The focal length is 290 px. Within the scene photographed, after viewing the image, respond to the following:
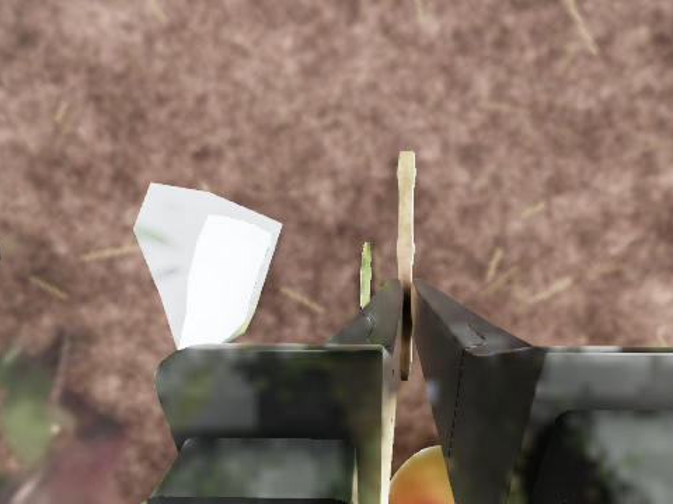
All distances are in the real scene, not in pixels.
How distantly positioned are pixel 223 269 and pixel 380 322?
0.493 feet

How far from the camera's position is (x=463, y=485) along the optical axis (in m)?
0.057

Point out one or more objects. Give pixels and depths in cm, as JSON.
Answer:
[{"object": "long green stem", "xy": [368, 276], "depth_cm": 18.0}]

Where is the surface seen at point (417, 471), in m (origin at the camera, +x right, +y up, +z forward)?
(0.042, -0.112, 0.143)

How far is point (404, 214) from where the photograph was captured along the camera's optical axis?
10.3 centimetres

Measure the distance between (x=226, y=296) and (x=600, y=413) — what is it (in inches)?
7.58

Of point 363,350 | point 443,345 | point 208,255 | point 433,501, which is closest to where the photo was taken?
point 363,350

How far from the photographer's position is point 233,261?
19.3 centimetres

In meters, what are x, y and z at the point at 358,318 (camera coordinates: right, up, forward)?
(0.006, -0.016, 0.071)

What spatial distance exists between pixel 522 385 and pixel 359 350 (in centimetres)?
2.3

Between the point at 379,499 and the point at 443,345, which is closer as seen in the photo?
the point at 379,499

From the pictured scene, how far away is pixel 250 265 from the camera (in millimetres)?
192

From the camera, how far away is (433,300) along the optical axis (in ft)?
0.263

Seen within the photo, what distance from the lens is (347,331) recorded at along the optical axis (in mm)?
64

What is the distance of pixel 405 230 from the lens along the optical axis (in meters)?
0.103

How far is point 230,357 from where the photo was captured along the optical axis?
3.7 centimetres

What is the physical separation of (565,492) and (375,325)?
1.64 inches

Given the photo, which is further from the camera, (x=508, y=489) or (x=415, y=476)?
(x=415, y=476)
